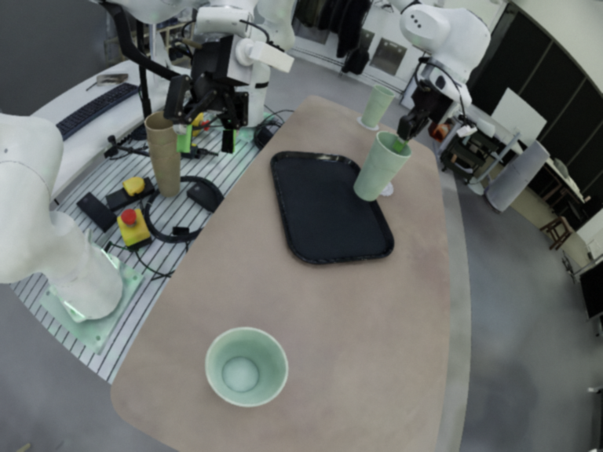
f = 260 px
Please compute the straight-line distance between the keyboard located at 105,100 and the beige cup located at 164,167. (in meters)
0.61m

Give the depth of the green cup located at 261,363 relative to the camera. (in meters)
0.35m

How far is it from the black tray located at 326,202 over to the black bar located at 124,199 (meters)?
0.57m

Could you estimate how far the black bar located at 124,199 is from the camera (meters)?
0.63m

Is the black tray located at 326,202 at less than 1m from the camera? True or false?
true

